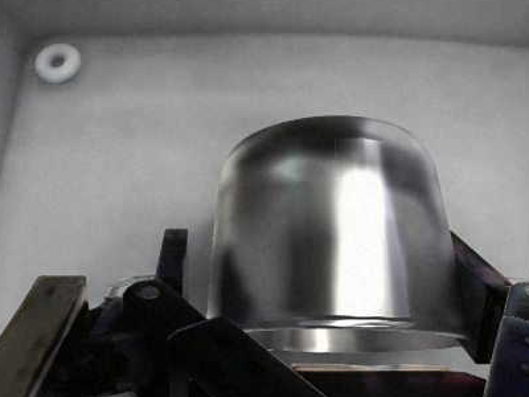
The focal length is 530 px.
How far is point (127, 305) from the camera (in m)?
0.115
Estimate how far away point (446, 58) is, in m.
0.243
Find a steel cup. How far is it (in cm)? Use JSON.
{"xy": [331, 269], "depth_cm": 12.4}
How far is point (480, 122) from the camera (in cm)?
22.5
